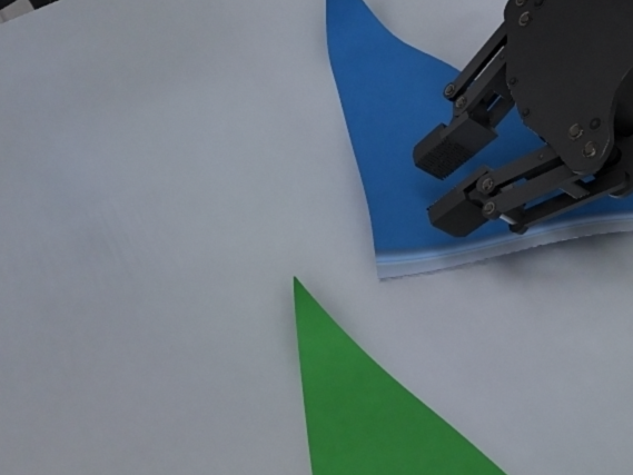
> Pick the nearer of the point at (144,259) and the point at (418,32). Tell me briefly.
The point at (144,259) is closer.
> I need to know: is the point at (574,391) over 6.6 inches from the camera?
yes
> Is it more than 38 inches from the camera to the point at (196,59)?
no
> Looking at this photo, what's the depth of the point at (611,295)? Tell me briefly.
14.6 inches from the camera.
